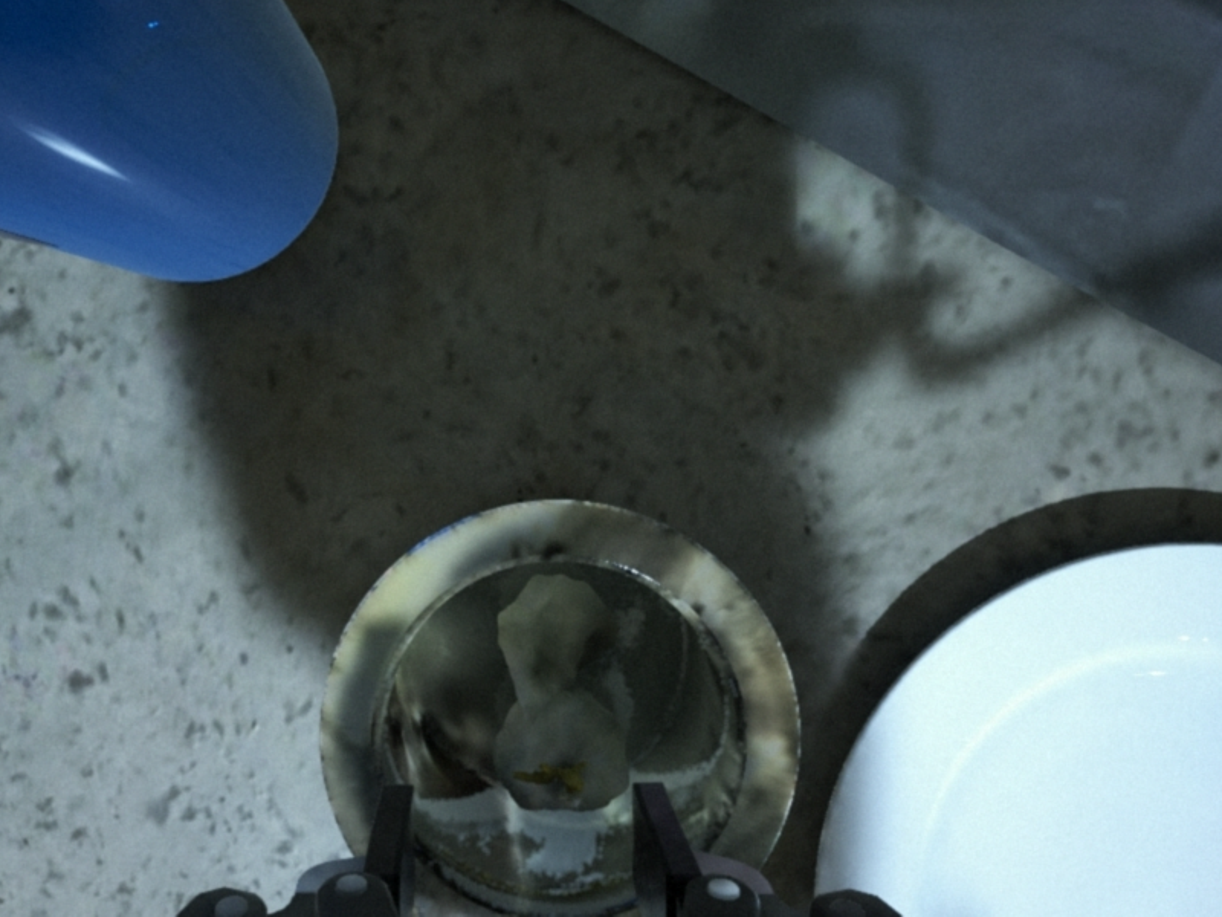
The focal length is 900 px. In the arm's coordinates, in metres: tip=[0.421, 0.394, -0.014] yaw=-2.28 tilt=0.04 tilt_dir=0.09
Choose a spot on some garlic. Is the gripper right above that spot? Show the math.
Garlic: pixel (533, 627)
Spot straight below the gripper: (519, 700)
Error right in the picture ≈ 0.005 m
Error up in the picture ≈ 0.022 m
Picture right, in the arm's axes = (cos(yaw), sin(yaw)) = (cos(-2.28), sin(-2.28)) = (-0.651, -0.759)
Picture up, in the arm's axes = (-sin(yaw), cos(yaw)) = (0.759, -0.651)
Move = error right × picture right + error up × picture up = 0.005 × (-0.651, -0.759) + 0.022 × (0.759, -0.651) = (0.013, -0.018) m
Goal = tip + move = (0.421, 0.394) + (0.013, -0.018) = (0.434, 0.376) m
Distance to move = √(0.013² + (-0.018)²) = 0.022 m
Lined up (within 0.02 m)? 0.022 ≥ 0.02, so no
